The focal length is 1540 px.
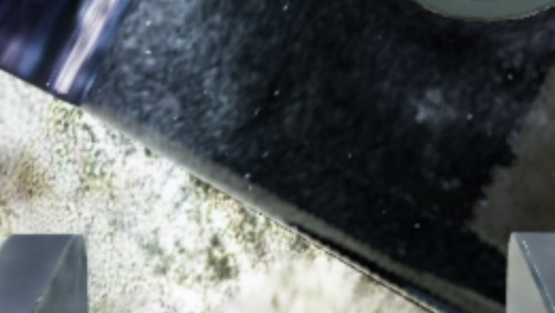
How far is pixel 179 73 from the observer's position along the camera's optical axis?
59.8cm

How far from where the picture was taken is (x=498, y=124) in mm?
490

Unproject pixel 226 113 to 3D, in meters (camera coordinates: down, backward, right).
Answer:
(-0.016, -0.573, -0.019)

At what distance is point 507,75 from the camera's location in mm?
494

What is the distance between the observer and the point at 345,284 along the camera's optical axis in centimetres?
57.5

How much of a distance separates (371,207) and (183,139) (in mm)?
94

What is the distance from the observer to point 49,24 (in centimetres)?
60.5

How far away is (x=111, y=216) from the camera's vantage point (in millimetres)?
672

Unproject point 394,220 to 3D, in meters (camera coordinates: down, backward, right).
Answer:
(0.021, -0.500, 0.038)

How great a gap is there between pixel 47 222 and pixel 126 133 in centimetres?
11.7

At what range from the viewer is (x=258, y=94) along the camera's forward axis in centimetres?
56.6

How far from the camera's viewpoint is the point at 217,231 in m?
0.627

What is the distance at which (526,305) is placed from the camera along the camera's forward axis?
11.4cm

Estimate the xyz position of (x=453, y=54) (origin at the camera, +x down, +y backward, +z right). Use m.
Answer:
(-0.034, -0.512, 0.059)
